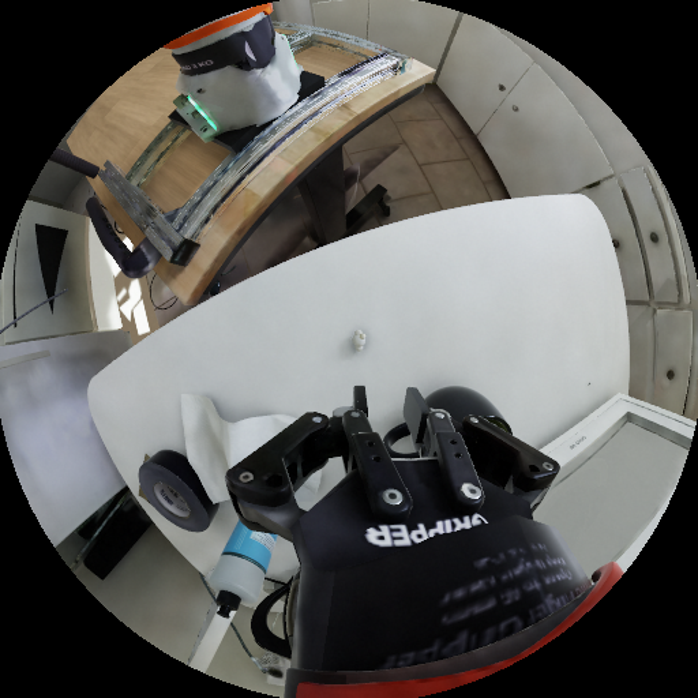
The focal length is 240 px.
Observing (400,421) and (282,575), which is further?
(282,575)

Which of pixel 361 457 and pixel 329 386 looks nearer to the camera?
pixel 361 457

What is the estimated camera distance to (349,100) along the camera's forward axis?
0.775 ft

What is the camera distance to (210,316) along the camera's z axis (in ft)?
0.947

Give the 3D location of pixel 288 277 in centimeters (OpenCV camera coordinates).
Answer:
(-7.3, -8.7, 28.2)

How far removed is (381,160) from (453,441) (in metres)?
1.266

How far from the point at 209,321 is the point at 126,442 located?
346mm

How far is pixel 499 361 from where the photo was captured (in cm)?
29.5

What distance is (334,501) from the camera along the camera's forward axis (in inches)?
2.62

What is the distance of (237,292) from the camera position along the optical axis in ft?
0.933

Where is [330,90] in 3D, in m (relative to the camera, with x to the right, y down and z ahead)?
(-0.026, -0.359, 0.203)

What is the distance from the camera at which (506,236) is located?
10.66 inches

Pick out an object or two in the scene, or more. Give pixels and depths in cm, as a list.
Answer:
- blue-labeled bottle (247, 552): 20.3 cm

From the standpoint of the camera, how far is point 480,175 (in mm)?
923

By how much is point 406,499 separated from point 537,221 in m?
0.422

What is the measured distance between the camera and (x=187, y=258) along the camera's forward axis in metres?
0.266

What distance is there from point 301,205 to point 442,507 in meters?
1.166

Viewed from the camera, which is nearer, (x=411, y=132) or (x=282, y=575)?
(x=282, y=575)
